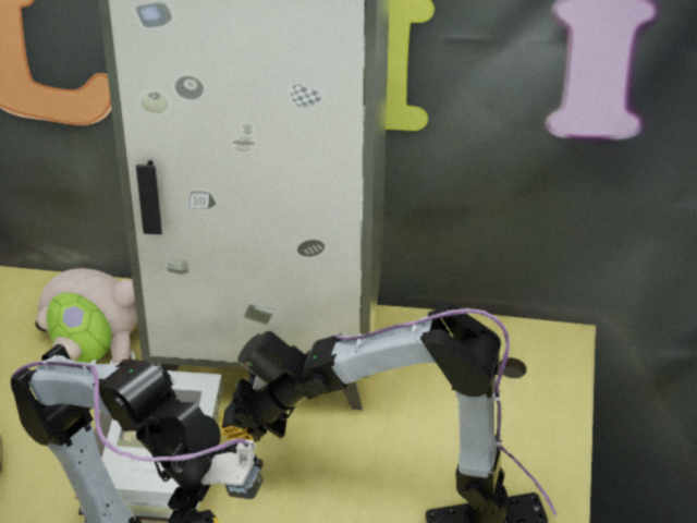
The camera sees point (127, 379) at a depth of 6.8 feet.
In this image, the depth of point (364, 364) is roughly 7.8 feet.
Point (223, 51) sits 7.4 feet from the camera.
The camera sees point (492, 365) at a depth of 7.6 feet.
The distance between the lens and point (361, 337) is 7.8 feet.
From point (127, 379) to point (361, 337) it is 1.4 feet.
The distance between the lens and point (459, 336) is 7.8 feet.
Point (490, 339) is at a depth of 7.7 feet.
